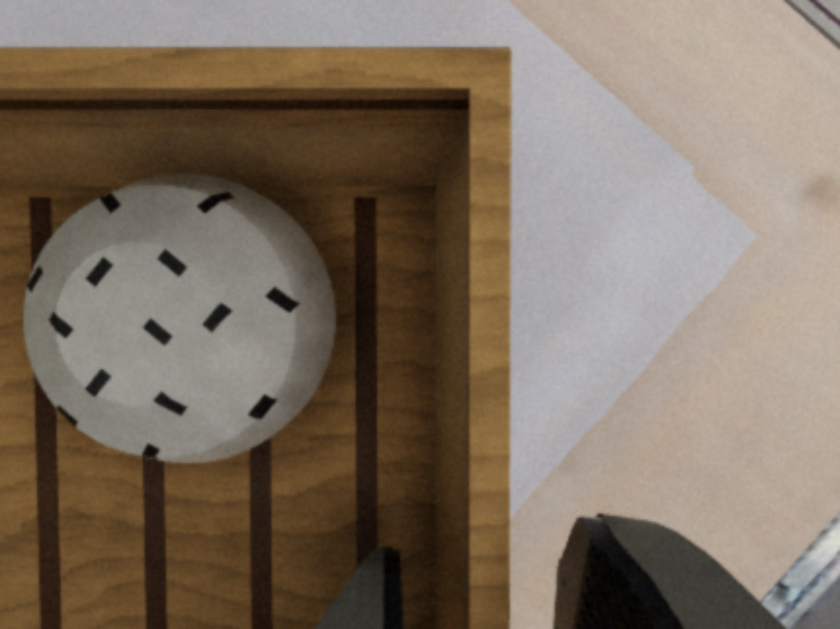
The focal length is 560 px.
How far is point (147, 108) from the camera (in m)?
0.075
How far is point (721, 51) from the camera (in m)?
0.214
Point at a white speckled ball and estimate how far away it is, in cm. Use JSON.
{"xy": [188, 346], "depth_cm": 7.9}
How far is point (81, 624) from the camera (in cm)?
10.6
